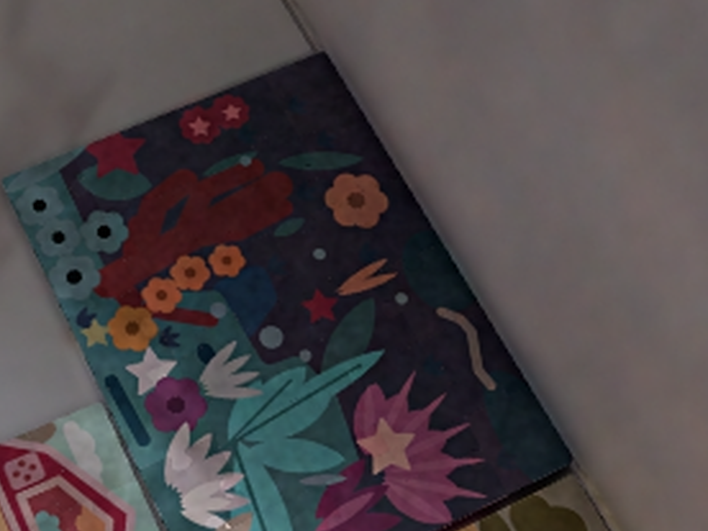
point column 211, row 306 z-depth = 881 mm
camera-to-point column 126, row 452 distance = 841 mm
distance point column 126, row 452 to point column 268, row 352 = 103 mm
